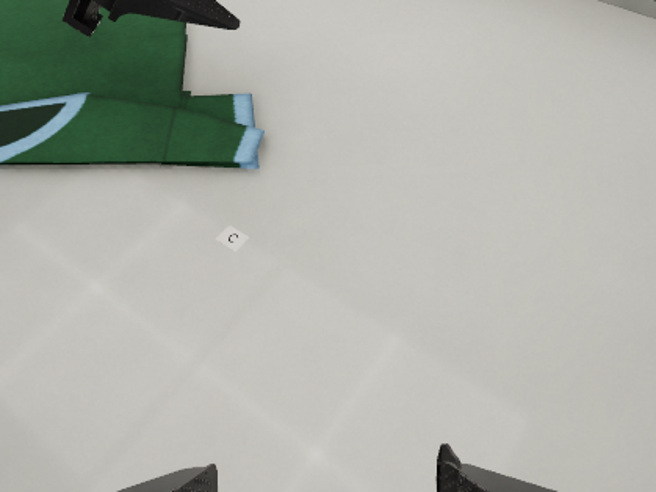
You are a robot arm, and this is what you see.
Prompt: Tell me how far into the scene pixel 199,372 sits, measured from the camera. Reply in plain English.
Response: The distance between the camera and pixel 199,372 comes out to 321 mm.

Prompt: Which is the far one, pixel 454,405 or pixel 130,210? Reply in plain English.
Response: For pixel 454,405 versus pixel 130,210, the deeper object is pixel 130,210.

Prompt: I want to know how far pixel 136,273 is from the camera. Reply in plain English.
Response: The distance between the camera and pixel 136,273 comes out to 358 mm.

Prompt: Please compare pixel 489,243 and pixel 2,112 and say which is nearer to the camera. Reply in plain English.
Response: Between pixel 2,112 and pixel 489,243, the nearer to the camera turns out to be pixel 489,243.

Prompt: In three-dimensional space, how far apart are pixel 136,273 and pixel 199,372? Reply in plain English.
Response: Pixel 136,273 and pixel 199,372 sit about 85 mm from each other.

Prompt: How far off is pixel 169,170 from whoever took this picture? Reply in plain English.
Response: Measured from the camera, pixel 169,170 is 410 mm away.

